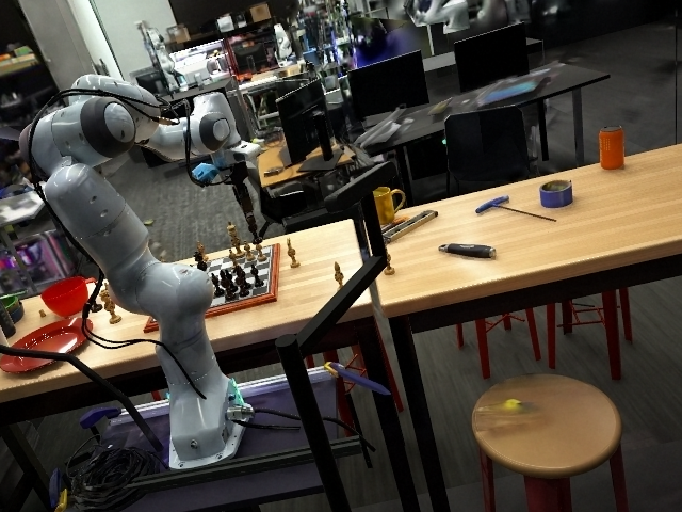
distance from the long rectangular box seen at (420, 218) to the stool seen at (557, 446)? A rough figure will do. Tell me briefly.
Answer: Best guess: 0.8 metres.
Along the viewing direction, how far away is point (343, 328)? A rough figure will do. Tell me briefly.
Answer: Somewhere near 1.5 metres.
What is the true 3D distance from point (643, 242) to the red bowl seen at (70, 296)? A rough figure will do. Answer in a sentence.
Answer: That's roughly 1.6 metres.
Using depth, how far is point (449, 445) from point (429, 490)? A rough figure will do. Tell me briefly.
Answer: Approximately 0.6 metres.
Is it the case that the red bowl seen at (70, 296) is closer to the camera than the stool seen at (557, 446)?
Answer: No
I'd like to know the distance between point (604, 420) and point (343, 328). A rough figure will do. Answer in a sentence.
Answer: It comes to 0.6 metres.
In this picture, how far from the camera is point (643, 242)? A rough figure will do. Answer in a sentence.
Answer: The camera is 1.4 metres from point (643, 242).
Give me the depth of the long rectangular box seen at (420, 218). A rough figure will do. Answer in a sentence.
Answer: Its depth is about 1.8 metres.
